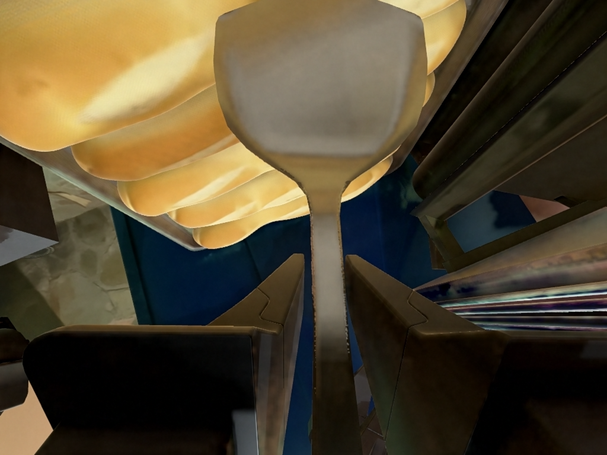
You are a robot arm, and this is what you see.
What is the distance between the camera and the metal spatula seen at [331, 87]? In centimetres, please. No need to be exact. Digits only. Answer: 13
Camera distance of the surface at [172, 41]? In centimetres, please. No need to be exact. Digits only. Answer: 15
More than 50 centimetres between the camera and the surface at [529, 143]? Answer yes or no. Answer: no
Looking at this photo, is the surface at [435, 256] farther from the camera than the surface at [533, 144]? Answer yes or no. Answer: yes
The surface at [19, 86] — depth? In centimetres, please. No need to be exact. Digits only. Answer: 13
How much distance lies between the surface at [418, 244] and the metal spatula seen at [331, 87], point to point? In centimetres, please. No need to be exact. Digits only. Answer: 56
